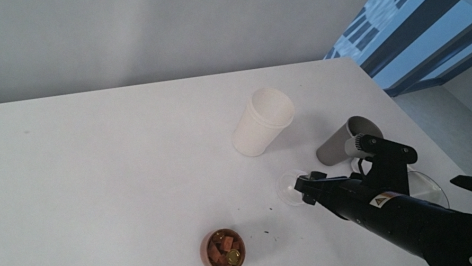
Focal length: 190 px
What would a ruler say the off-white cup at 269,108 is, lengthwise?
6.6 in
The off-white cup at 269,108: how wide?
3.8 in
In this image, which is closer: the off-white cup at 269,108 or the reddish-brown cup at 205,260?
The reddish-brown cup
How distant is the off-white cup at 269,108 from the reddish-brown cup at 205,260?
14.1 in
